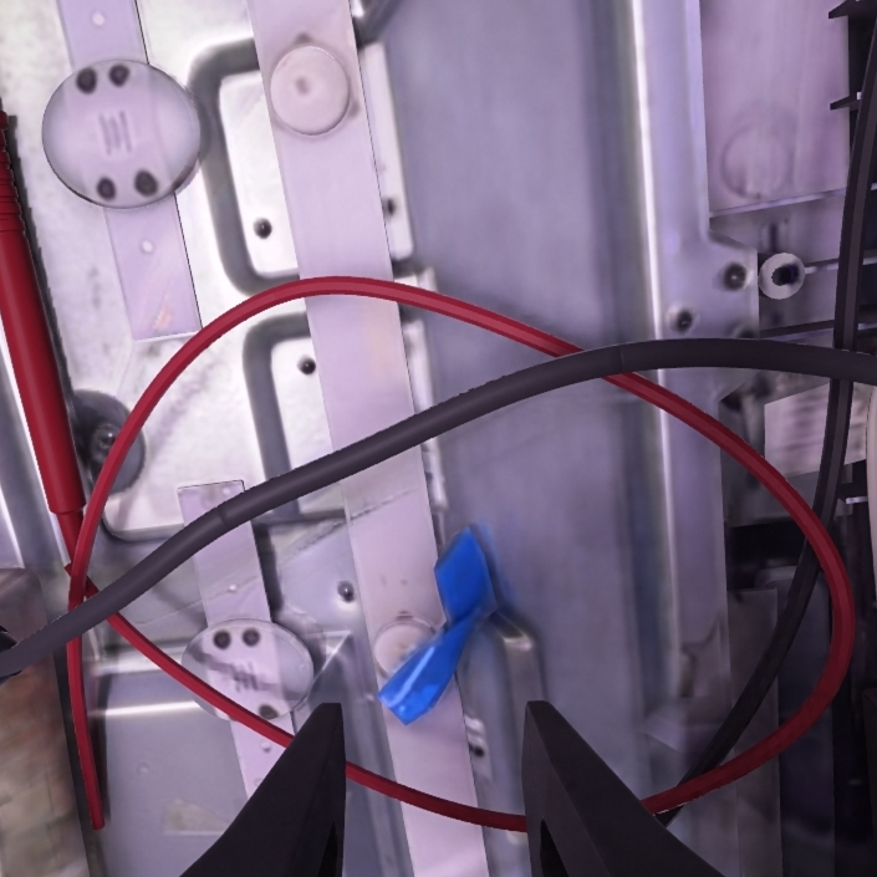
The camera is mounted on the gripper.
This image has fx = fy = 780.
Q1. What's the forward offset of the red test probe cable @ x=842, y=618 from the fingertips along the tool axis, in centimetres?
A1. 1.8 cm

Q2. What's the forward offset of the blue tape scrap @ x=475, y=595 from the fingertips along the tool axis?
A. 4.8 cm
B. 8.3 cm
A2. A

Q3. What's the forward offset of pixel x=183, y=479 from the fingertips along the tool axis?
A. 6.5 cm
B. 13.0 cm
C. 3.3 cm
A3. A

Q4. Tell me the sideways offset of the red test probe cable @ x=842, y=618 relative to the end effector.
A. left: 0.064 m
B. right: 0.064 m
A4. B

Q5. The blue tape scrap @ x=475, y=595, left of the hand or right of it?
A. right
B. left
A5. A

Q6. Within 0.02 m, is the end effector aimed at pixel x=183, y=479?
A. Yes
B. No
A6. B

